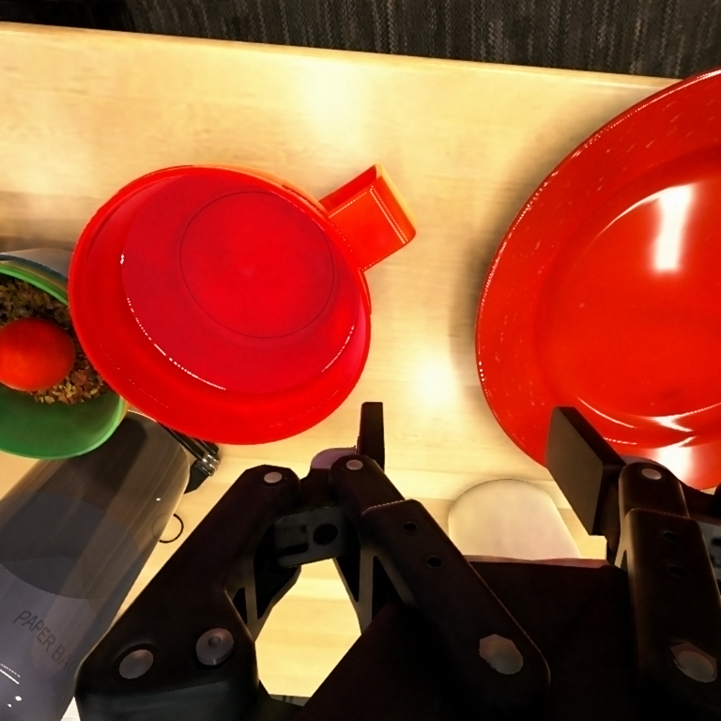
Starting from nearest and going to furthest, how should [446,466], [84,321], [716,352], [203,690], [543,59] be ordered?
[203,690], [84,321], [716,352], [446,466], [543,59]

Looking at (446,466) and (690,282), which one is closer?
(690,282)

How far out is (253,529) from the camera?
97 mm

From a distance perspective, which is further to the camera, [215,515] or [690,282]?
[690,282]

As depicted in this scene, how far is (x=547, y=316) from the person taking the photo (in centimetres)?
30.5

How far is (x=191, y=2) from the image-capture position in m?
1.060

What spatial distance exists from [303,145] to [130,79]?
9.1 centimetres

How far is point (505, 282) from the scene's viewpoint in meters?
0.276

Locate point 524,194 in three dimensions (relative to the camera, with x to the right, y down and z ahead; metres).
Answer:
(0.090, -0.091, 0.276)

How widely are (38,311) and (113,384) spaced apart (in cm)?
8.4

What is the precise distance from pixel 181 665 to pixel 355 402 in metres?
0.280

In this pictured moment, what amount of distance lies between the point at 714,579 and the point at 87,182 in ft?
1.045

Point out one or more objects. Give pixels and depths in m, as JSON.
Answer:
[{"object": "red container", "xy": [209, 329], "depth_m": 0.277}]

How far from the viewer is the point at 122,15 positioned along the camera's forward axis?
0.985 meters

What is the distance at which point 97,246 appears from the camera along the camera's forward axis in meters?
0.228

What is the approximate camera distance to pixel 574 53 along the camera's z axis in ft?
3.504

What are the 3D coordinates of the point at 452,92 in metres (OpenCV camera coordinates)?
(0.046, -0.134, 0.253)

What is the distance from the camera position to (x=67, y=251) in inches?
11.63
